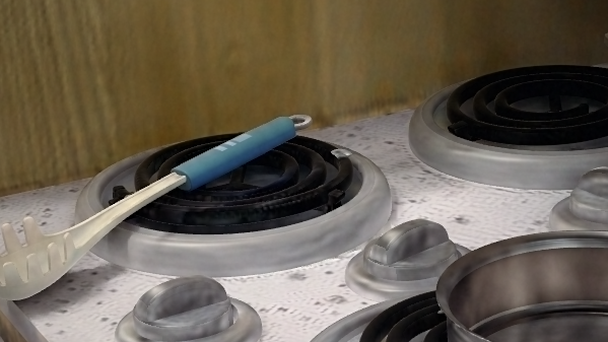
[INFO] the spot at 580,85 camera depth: 85.3 centimeters
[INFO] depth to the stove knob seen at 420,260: 68.6 centimeters
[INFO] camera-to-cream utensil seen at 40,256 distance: 71.7 centimeters
